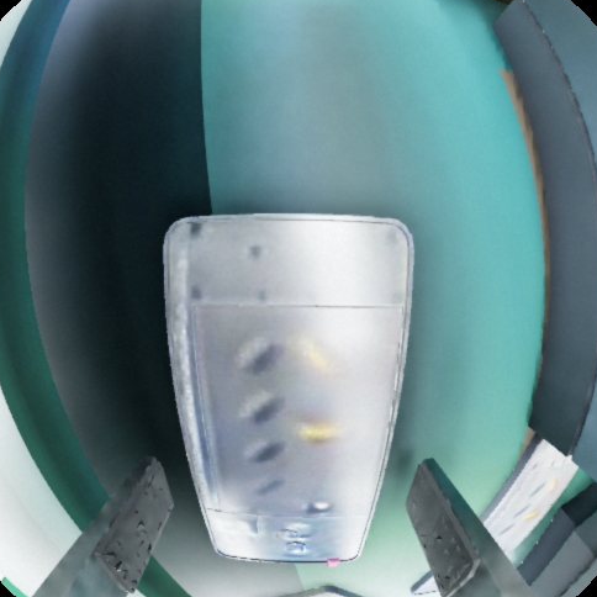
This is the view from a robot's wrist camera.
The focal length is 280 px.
### Distance of the spot at pixel (239, 255) from the lens in centimeters?
7.8 cm

### What distance is the spot at pixel (574, 405) from the camera at in centimeters?
6.5 cm

### Give me the depth of the spot at pixel (274, 269). Give it in centimeters.
7.9 cm

### Say the depth of the spot at pixel (518, 248). Give it in centimeters.
8.2 cm

### So how far away from us is the spot at pixel (10, 376) in this picture in centimeters?
6.8 cm

### Report the point-to-point distance between the spot at pixel (1, 254) and the spot at pixel (274, 269). Give it in centimeters.
11.8 cm

### Can you tell how far the spot at pixel (1, 254) is from the camera in centimeters?
6.9 cm

### Need depth of the spot at pixel (422, 237) from the camera. Give it in centimeters.
8.3 cm

